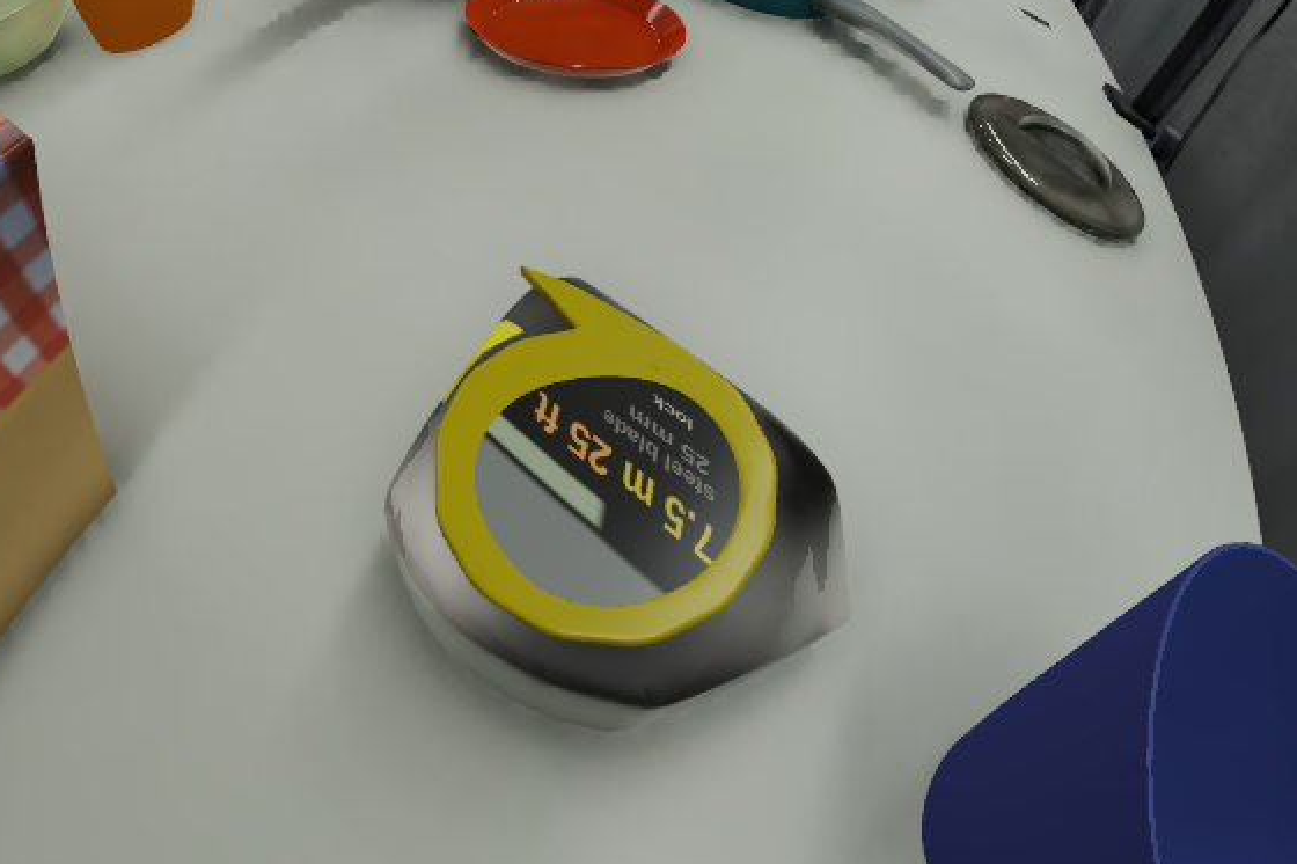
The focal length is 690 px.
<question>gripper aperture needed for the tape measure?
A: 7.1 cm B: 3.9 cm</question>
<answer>A</answer>
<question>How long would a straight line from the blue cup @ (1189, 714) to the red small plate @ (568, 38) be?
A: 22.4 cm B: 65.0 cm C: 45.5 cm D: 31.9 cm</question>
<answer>D</answer>
